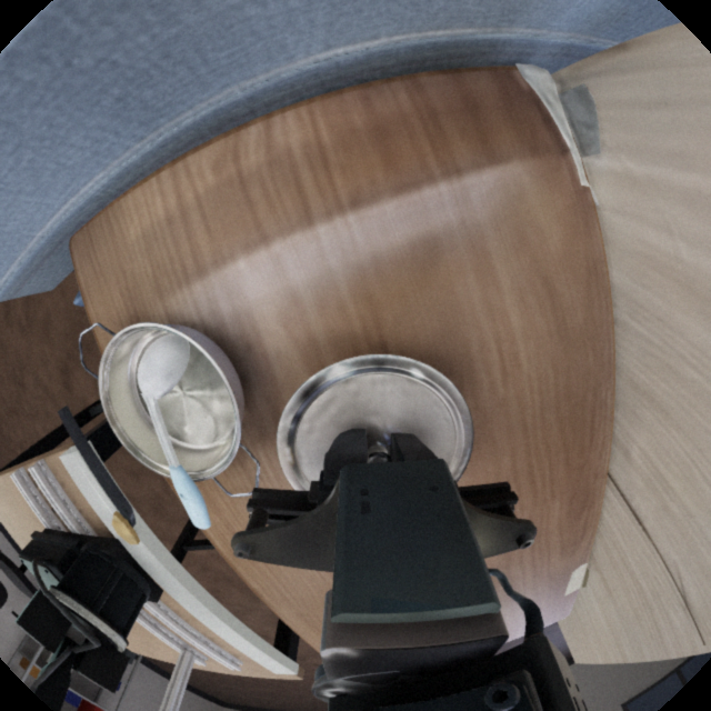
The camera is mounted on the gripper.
**Question:** Is the camera closer to the spot at pixel x=496, y=647 than to the spot at pixel x=190, y=496? True or false?
**Answer:** true

**Question:** What's the camera's distance to the spot at pixel x=358, y=416 in cm? Number only.
**Answer:** 14.6

**Question:** Measure how far the spot at pixel x=496, y=647 and the spot at pixel x=17, y=331 are from each other. I need it in cm. Number only.
**Answer:** 176.8

**Question:** Guess how far the spot at pixel x=381, y=493 is from the lens. I need it in cm. Number only.
**Answer:** 6.6

**Question:** quick q: the spot at pixel x=587, y=449 under 30 centimetres from the cam? True or false?
**Answer:** true

**Question:** How far from the camera would you say the spot at pixel x=182, y=261 is in cm? Number only.
**Answer:** 16.5

**Question:** is the spot at pixel x=17, y=331 closer than 38 centimetres to the camera
True or false?
**Answer:** false

